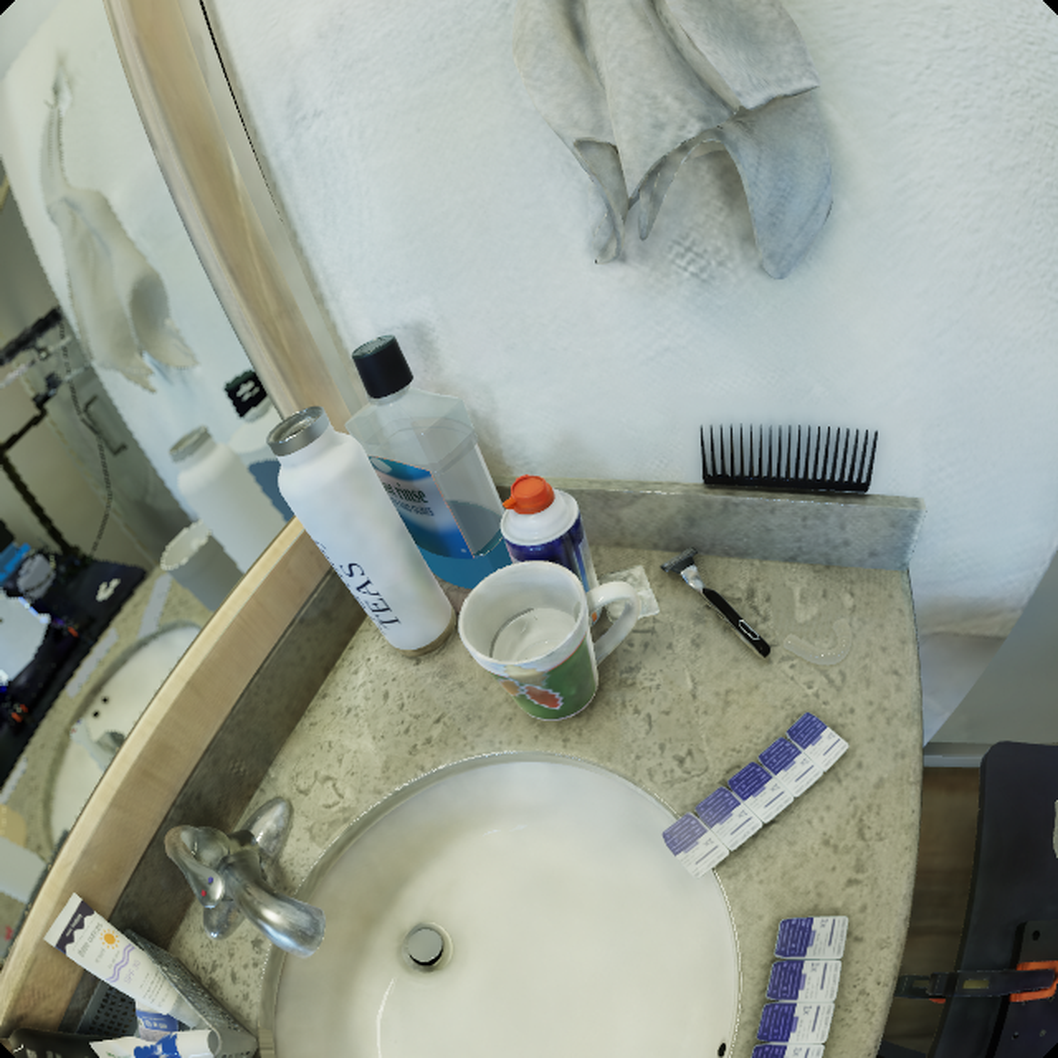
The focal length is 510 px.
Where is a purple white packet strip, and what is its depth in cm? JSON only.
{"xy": [764, 797], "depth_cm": 29.2}
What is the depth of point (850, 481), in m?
0.370
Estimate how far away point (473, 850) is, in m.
0.444
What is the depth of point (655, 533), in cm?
48.6
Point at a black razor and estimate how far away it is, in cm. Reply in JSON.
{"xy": [693, 579], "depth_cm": 45.4}
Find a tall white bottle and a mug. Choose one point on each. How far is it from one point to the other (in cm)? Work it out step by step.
Tall white bottle: pixel (313, 465), depth ≈ 34.3 cm
Mug: pixel (546, 676), depth ≈ 33.4 cm
Offset in the image plane ≈ 22.2 cm
Depth offset = 34.3 - 33.4 = 0.9 cm
Straight-line distance = √(offset in the image plane² + depth offset²) = √(22.2² + 0.9²) = 22.2 cm
